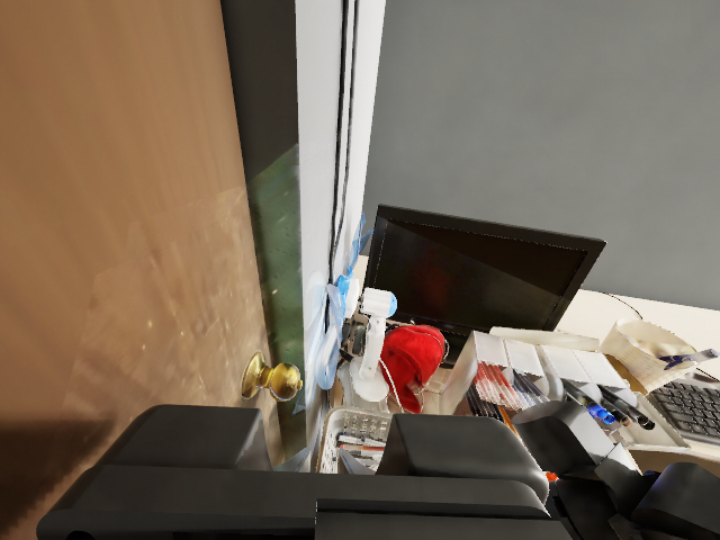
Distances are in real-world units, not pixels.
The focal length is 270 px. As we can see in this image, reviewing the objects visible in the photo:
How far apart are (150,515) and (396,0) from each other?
2.946 feet

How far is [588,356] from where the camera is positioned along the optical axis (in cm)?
48.5

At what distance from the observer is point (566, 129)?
2.477ft

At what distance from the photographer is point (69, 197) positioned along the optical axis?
111mm

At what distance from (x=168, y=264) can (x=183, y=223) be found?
0.03m

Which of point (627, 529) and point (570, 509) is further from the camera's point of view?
point (570, 509)

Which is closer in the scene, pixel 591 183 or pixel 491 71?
pixel 491 71

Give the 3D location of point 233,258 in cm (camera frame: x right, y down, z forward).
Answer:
(-13.1, -1.2, 26.4)

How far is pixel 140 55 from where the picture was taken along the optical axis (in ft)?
0.44

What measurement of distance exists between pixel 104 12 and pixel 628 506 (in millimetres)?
488

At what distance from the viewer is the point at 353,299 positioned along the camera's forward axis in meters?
0.47

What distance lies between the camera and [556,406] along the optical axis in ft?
1.02

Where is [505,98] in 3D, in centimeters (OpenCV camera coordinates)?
(35.8, -43.3, 72.8)

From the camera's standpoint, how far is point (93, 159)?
119mm

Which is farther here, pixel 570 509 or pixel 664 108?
pixel 664 108

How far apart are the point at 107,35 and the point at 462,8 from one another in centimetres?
78.8

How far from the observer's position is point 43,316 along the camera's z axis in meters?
0.11

